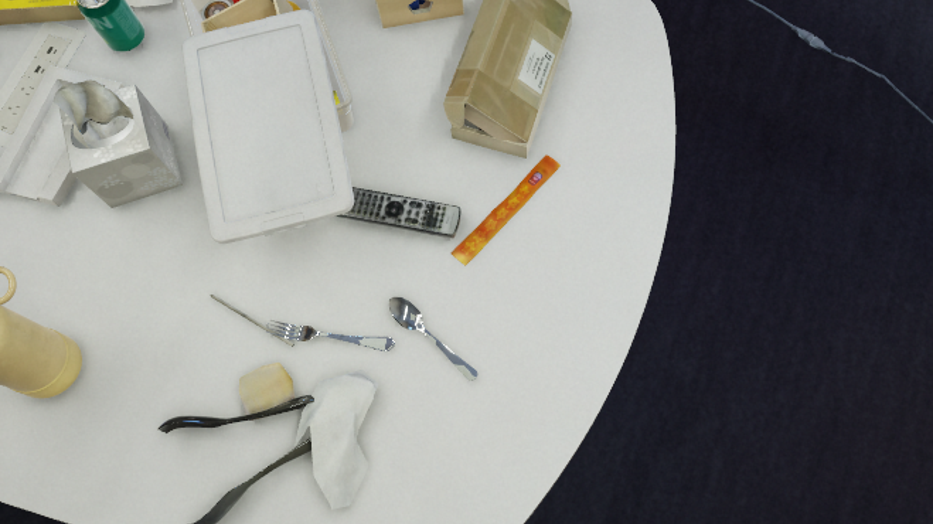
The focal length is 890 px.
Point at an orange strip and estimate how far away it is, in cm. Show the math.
Location: (465, 255)
Opposite edges: (457, 260), (554, 160)
Size in the image = √((554 − 457)² + (260 − 160)²) = 139 px
Actual size ≈ 22.0 cm
Depth = focal length × actual size ÷ size in the image = 890 × 22.0 ÷ 139 = 140.9 cm
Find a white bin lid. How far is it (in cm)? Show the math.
Location: (296, 164)
Opposite edges: (194, 141), (336, 112)
Size in the image = √((336 − 194)² + (141 − 112)²) = 145 px
Actual size ≈ 20.7 cm
Depth = focal length × actual size ÷ size in the image = 890 × 20.7 ÷ 145 = 127.1 cm
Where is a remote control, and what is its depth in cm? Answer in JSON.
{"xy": [361, 211], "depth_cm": 133.4}
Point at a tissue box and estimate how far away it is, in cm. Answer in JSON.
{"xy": [142, 155], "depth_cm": 125.7}
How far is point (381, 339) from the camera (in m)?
1.278
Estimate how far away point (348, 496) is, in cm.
119.1
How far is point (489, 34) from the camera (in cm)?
134.3
